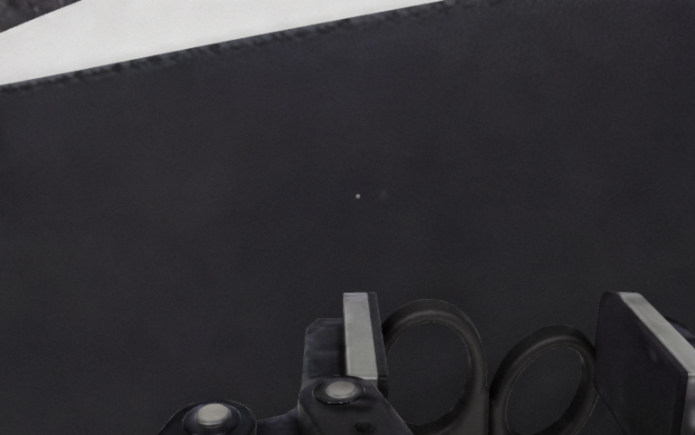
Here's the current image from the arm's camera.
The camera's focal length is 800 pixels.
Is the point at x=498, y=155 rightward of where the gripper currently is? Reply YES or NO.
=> YES
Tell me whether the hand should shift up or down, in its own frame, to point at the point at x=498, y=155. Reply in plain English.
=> For pointing at the point at x=498, y=155, the required vertical shift in the end effector's frame is up.
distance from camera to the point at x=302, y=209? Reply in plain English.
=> Relative to the camera, the point at x=302, y=209 sits at a depth of 21.7 centimeters.
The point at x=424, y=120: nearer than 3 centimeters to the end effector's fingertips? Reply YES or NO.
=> NO
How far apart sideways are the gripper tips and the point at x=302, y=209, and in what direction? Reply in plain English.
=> The sideways correction needed to align the end effector with the point at x=302, y=209 is 3.9 centimeters to the left.
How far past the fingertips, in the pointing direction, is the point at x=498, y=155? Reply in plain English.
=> The forward distance from the fingertips along the gripper's pointing direction to the point at x=498, y=155 is 5.8 centimeters.
